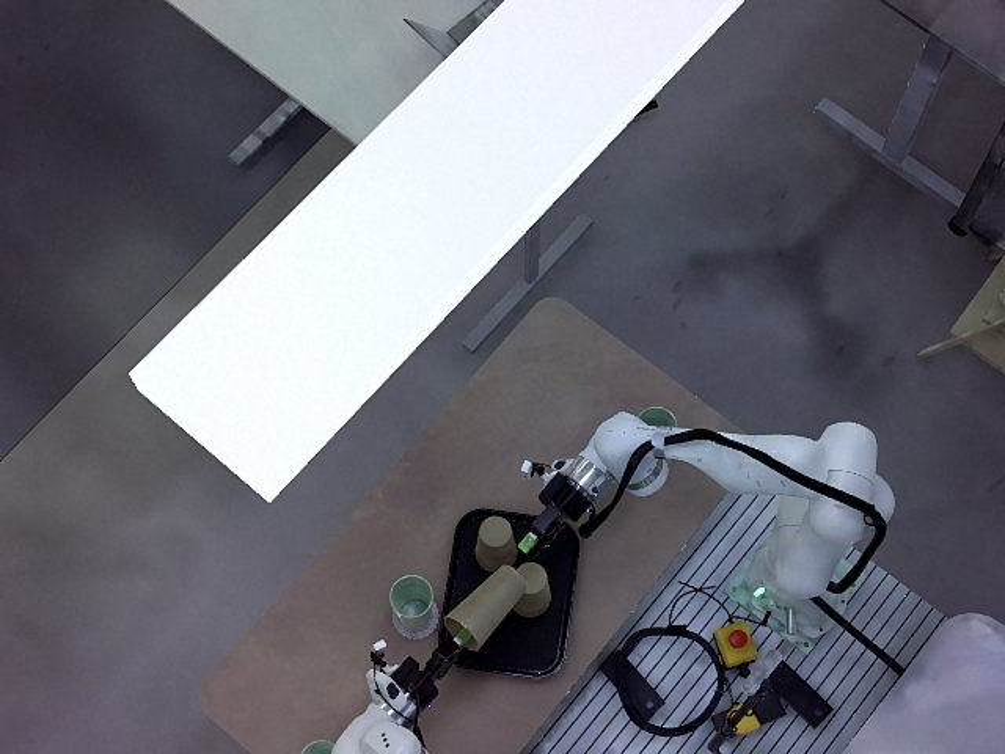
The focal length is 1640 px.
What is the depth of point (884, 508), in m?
2.996
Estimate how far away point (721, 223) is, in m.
4.774
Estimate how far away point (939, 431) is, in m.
4.537
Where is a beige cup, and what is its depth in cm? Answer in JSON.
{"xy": [504, 586], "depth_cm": 312.1}
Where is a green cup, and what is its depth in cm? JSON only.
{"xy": [416, 605], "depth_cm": 343.9}
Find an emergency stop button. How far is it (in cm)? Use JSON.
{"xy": [727, 644], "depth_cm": 350.0}
